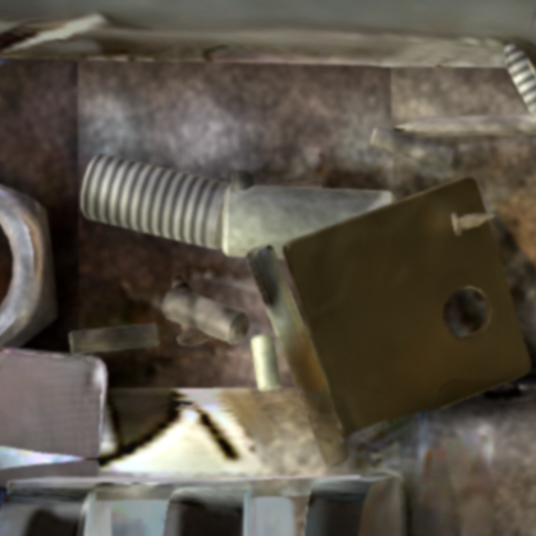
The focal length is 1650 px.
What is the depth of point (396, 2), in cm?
29.4
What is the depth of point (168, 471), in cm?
29.2
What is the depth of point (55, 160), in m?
0.31
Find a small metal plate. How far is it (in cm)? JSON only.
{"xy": [44, 407], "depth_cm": 29.1}
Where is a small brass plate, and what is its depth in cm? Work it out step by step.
Position in the image: (402, 369)
Edges: (286, 359), (508, 283)
Size in pixels = sqrt((508 - 286)^2 + (359 - 283)^2) = 235 px
Physical size: about 4.3 cm
Distance from the camera = focal length * physical size / size in pixels = 1650 * 4.3 / 235 = 30.2 cm
